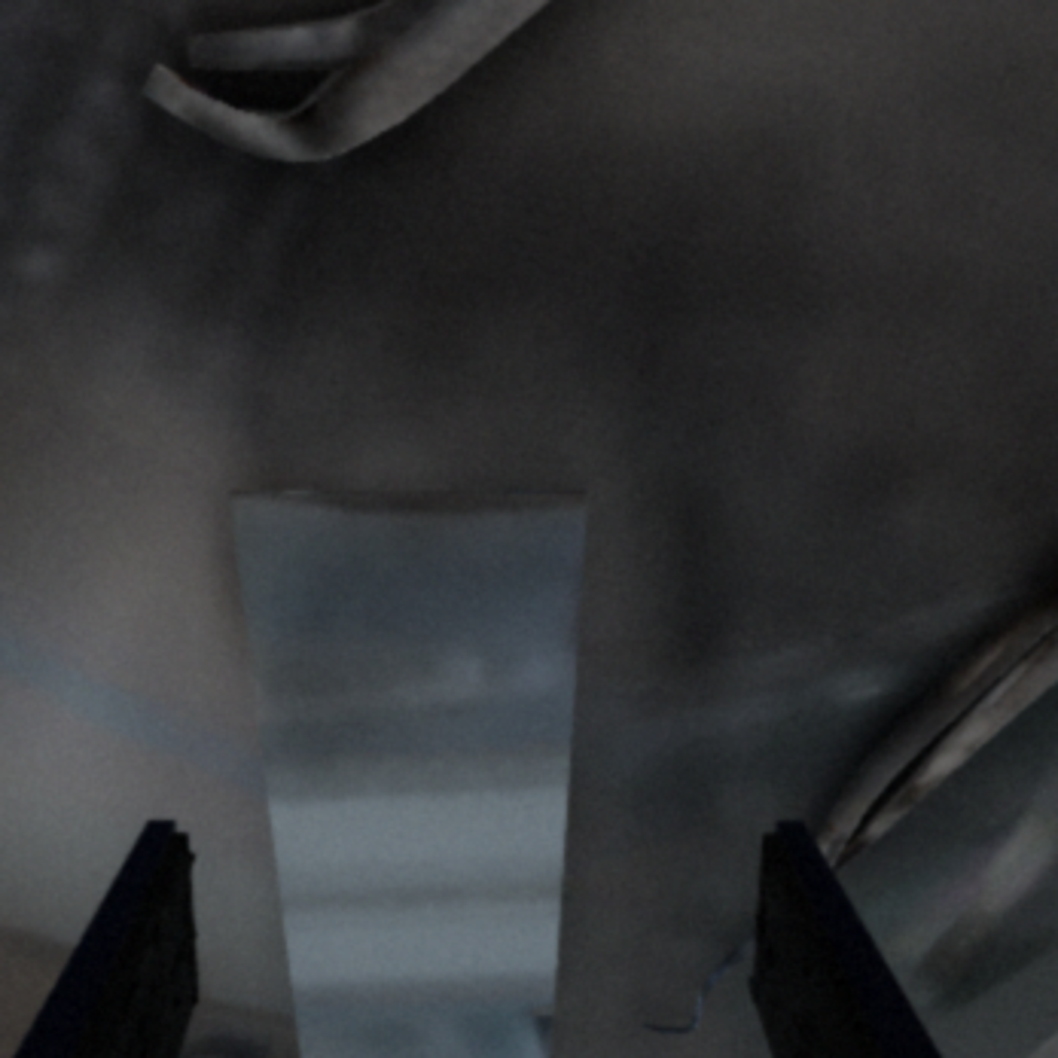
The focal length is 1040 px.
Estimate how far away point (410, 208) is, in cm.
12.6
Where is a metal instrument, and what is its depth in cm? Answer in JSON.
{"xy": [843, 815], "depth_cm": 17.1}
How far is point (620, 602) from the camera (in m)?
0.155
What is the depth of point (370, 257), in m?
0.129
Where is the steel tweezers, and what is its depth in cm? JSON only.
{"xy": [1004, 699], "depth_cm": 15.8}
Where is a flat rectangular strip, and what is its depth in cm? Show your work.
Location: (419, 718)
Opposite edges: (268, 807), (566, 807)
Size in pixels = 566 - 268 = 298 px
Actual size ≈ 5.0 cm
Distance = focal length × actual size / size in pixels = 1040 × 5.0 / 298 = 17.4 cm
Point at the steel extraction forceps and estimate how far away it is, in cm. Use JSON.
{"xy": [425, 50], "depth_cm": 10.8}
